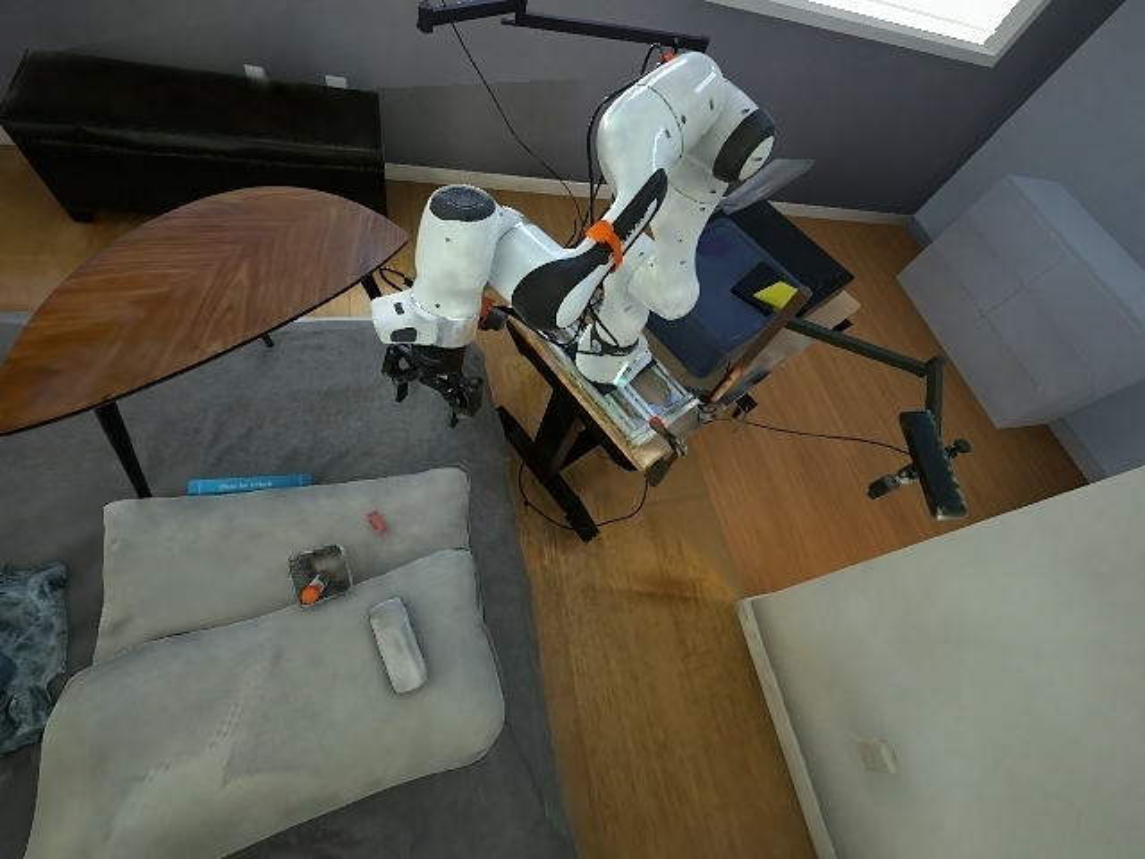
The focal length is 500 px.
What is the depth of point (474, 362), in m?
1.684
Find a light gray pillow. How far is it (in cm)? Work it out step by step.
Pixel: (262, 695)
Opposite edges: (223, 626), (285, 828)
Size in the image = √((285 − 223)² + (828 − 626)²) = 211 px
Actual size ≈ 35.5 cm
Depth = focal length × actual size ÷ size in the image = 500 × 35.5 ÷ 211 = 84.1 cm
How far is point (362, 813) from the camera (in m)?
0.988
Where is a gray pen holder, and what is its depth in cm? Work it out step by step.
Pixel: (324, 555)
Opposite edges: (311, 549), (327, 599)
Size in the image = √((327 − 311)² + (599 − 549)²) = 52 px
Actual size ≈ 10.0 cm
Depth = focal length × actual size ÷ size in the image = 500 × 10.0 ÷ 52 = 96.2 cm
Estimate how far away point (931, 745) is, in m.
1.237
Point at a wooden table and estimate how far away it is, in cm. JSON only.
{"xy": [235, 258], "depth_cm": 98.7}
